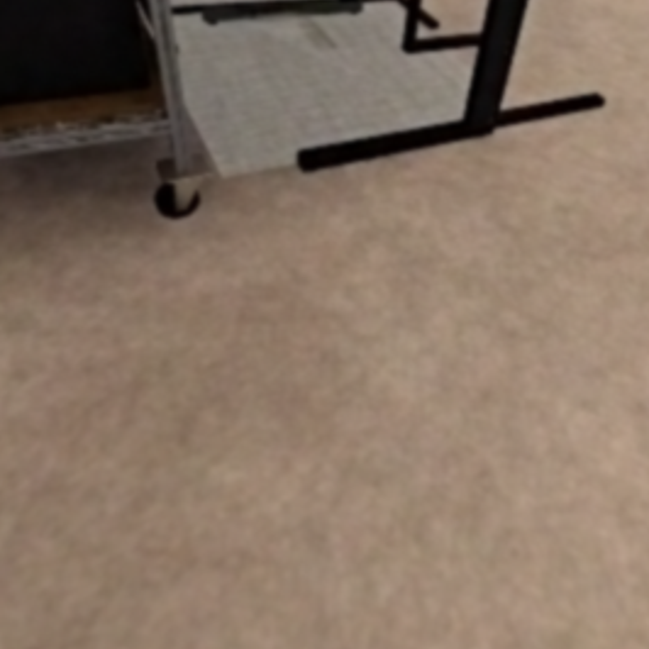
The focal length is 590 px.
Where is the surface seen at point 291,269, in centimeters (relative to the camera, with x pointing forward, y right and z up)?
(76.6, -3.2, 8.1)

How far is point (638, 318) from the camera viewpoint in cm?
72.2

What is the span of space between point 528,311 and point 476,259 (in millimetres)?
104

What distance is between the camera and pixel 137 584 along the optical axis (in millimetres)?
550

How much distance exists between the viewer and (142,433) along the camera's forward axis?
631mm

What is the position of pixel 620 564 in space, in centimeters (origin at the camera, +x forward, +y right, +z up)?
(54.4, 27.7, -21.2)

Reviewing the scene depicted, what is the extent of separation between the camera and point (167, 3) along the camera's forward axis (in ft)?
1.957

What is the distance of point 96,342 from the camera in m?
0.696

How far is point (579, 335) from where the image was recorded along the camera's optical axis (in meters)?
0.704

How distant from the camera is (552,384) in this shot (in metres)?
0.661

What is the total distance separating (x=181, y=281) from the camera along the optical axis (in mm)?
751

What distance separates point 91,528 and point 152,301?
0.820 feet

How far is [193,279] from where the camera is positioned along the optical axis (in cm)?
75.4

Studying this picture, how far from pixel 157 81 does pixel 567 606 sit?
27.95 inches

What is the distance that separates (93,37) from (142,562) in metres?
0.519

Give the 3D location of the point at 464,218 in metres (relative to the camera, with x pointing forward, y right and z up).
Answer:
(0.837, 0.214, 0.165)
